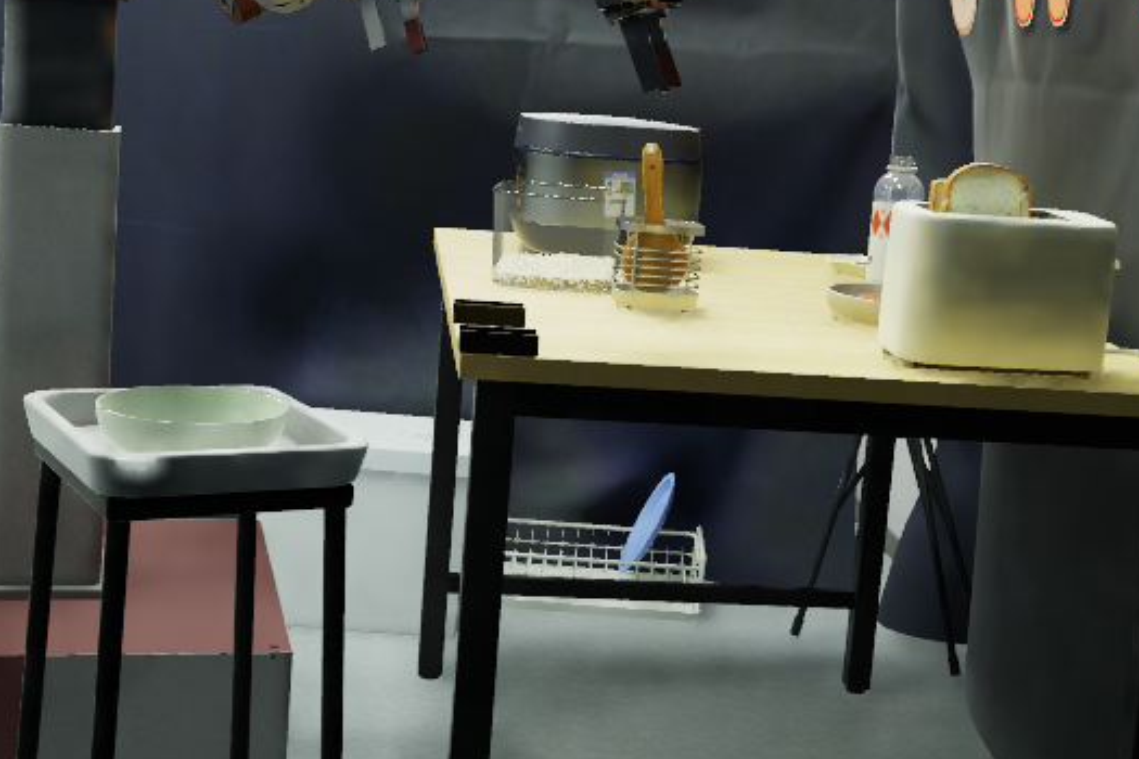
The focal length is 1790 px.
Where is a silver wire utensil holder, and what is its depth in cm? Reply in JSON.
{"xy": [625, 298], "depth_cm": 209.7}
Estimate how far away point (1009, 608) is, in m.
2.649
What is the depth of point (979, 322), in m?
1.824
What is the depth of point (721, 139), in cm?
328.0
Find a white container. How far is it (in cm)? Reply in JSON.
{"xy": [74, 421], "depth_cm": 156.0}
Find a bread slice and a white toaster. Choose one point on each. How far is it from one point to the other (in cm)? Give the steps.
Bread slice: at (979, 187), depth ≈ 183.2 cm
White toaster: at (1057, 322), depth ≈ 183.6 cm
Offset across the image ≈ 15.9 cm
Depth offset = 183.6 − 183.2 = 0.4 cm
Straight-line distance = √(offset across the image² + depth offset²) = √(15.9² + 0.4²) = 15.9 cm
